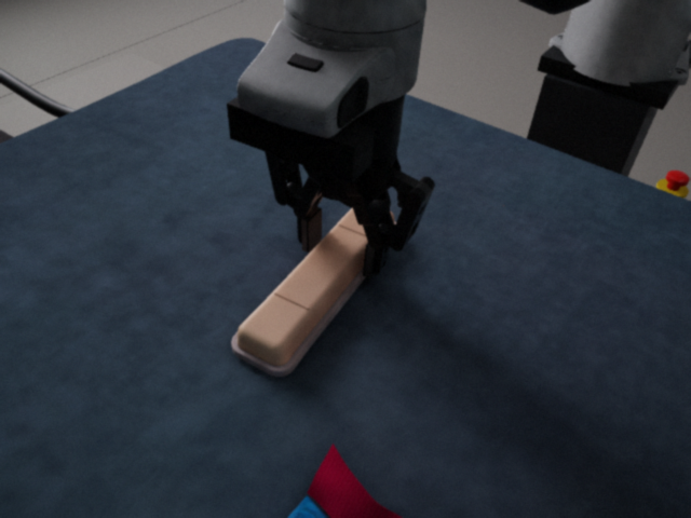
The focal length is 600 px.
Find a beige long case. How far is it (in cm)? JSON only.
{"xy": [293, 322], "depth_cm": 44.1}
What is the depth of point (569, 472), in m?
0.39
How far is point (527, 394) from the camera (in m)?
0.43
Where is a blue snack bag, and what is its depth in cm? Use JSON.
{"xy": [335, 475], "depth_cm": 35.3}
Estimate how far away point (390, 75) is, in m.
0.36
